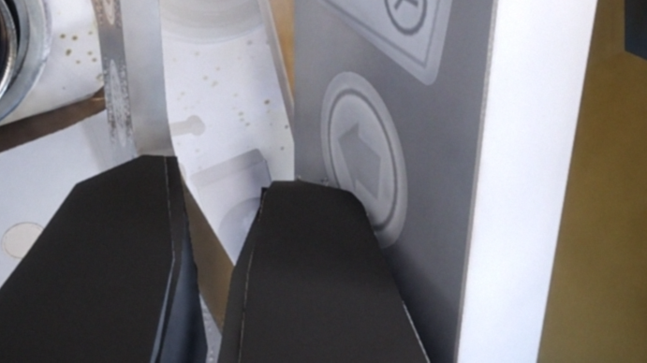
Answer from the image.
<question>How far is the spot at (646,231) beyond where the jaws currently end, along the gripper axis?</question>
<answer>10.8 centimetres</answer>
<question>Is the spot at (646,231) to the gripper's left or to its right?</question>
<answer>right</answer>
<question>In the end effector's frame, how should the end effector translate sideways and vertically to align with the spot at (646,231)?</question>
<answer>right 9.8 centimetres, down 7.3 centimetres</answer>
